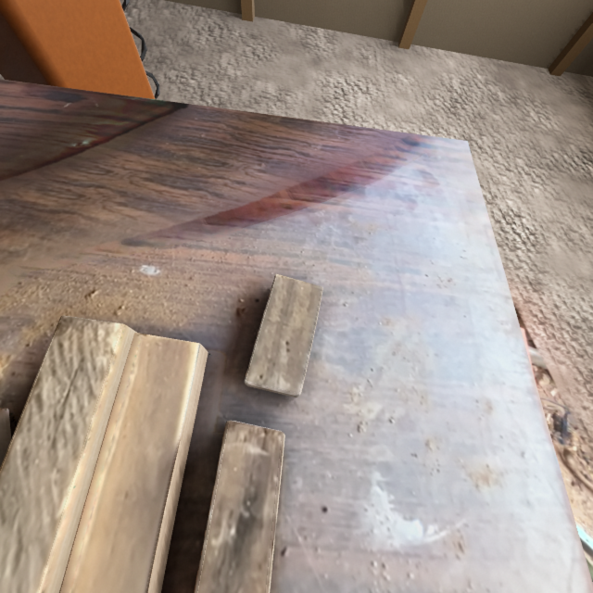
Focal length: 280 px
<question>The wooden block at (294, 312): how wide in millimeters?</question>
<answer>I'd put it at 22 millimeters.</answer>
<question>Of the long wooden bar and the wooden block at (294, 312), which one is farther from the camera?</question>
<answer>The wooden block, by depth.</answer>
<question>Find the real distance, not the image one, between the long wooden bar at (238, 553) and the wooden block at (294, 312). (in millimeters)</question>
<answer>I'd say 76 millimeters.</answer>
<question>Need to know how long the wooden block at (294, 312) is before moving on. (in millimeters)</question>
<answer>Looks like 46 millimeters.</answer>
